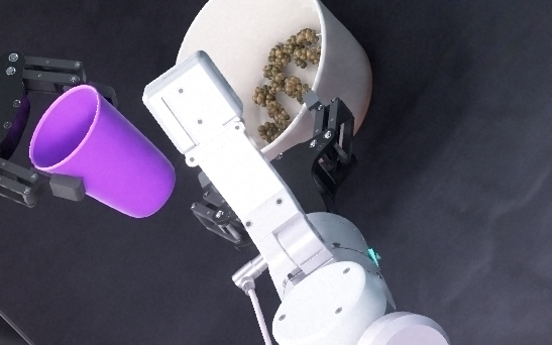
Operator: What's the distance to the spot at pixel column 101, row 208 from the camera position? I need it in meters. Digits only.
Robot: 2.06
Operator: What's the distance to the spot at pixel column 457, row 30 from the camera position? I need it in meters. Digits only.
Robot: 1.88
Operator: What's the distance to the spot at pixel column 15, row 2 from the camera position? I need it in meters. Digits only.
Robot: 2.18
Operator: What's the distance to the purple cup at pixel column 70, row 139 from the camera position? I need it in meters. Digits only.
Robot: 1.91
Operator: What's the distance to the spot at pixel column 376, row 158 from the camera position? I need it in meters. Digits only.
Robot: 1.90
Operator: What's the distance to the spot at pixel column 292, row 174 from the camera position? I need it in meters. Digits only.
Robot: 1.72
